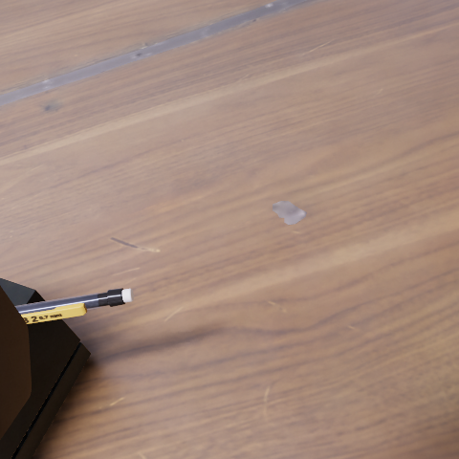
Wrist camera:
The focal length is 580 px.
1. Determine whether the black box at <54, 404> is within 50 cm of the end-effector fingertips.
Yep.
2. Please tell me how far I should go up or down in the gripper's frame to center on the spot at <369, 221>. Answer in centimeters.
Down by 2.4 cm.
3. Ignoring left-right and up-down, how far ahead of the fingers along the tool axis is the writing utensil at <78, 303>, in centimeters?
16.9 cm.
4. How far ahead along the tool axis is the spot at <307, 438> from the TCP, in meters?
0.187 m.
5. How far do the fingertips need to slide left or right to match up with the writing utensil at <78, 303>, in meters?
Left by 0.068 m.
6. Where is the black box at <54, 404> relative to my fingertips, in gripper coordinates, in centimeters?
Left by 9.5 cm, down by 11.7 cm and forward by 21.5 cm.
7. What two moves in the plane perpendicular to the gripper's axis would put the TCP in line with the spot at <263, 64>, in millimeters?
Right by 33 mm and up by 84 mm.
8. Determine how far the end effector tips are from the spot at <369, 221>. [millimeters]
290 mm.
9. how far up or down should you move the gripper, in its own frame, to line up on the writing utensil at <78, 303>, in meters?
Down by 0.044 m.
